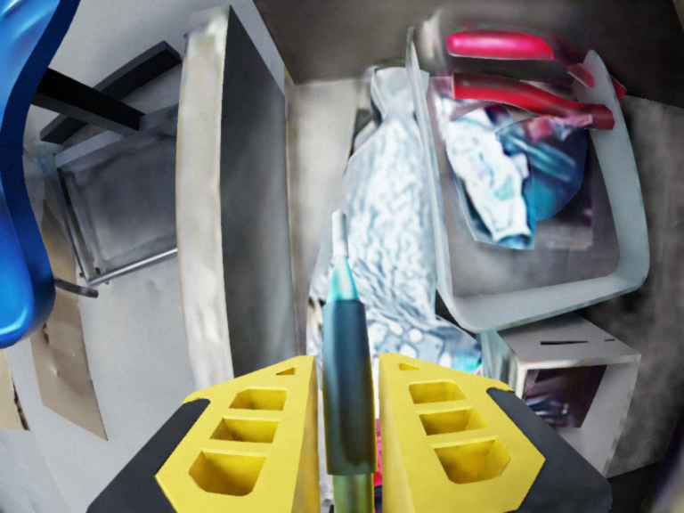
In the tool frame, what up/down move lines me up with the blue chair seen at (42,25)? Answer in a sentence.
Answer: It's 158 mm up.
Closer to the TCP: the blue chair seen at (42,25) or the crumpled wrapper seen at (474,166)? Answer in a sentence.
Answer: It would be the crumpled wrapper.
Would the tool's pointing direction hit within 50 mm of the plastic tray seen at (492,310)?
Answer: No
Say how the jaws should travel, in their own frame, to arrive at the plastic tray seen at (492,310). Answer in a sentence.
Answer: You'd move 88 mm right, 45 mm down and 83 mm forward.
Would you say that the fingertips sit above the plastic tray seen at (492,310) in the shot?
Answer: No.
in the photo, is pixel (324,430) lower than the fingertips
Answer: Yes.
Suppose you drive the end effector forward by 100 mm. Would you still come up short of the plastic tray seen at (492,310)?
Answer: No
